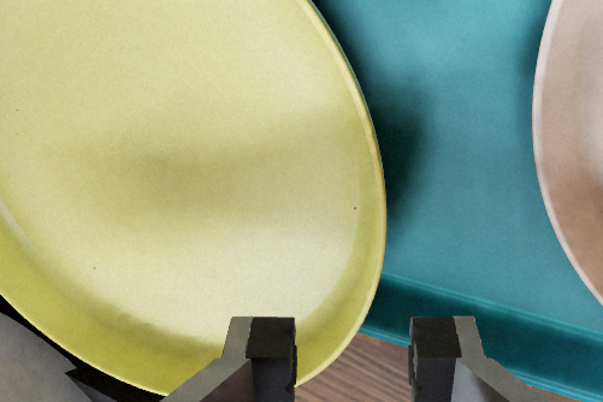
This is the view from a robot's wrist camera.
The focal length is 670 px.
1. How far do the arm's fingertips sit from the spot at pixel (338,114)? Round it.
I'd put it at 7 cm.
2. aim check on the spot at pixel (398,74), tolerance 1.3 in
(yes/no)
no
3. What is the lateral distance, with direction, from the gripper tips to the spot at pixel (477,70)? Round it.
Approximately 3 cm right.
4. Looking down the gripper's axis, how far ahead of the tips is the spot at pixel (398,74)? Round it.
About 7 cm.
